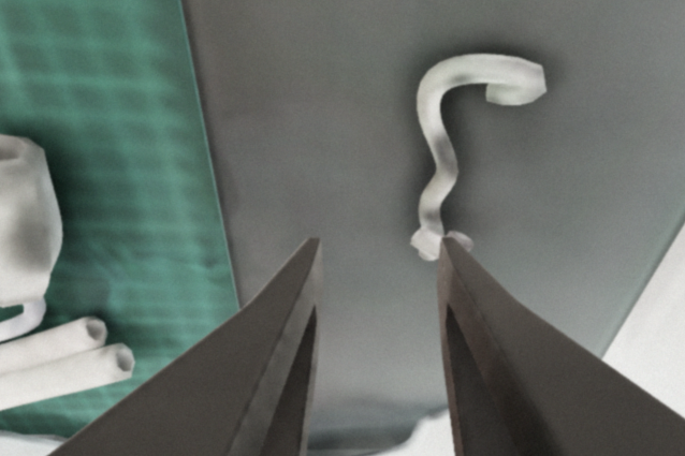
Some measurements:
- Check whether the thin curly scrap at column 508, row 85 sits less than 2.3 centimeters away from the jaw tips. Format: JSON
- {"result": false}
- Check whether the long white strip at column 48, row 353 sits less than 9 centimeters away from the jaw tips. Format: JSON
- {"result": false}
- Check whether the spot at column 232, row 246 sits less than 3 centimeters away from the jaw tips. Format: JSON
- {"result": false}
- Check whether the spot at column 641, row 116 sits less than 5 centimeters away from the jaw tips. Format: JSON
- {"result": false}
